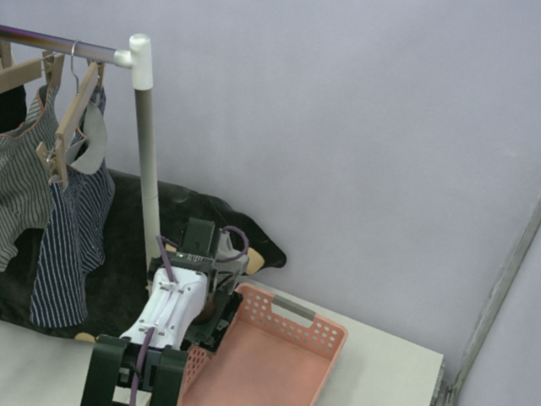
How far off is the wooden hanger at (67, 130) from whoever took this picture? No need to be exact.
Maybe 81cm.

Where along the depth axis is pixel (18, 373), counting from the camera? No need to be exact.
About 108cm from the camera.

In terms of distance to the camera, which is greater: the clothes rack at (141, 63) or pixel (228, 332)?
Pixel (228, 332) lies farther out.

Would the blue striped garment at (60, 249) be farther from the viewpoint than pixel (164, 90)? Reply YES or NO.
NO.

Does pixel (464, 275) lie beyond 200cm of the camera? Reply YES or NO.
NO.

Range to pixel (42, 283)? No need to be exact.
Around 86cm.

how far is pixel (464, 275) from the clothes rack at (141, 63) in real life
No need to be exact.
They're about 66cm apart.

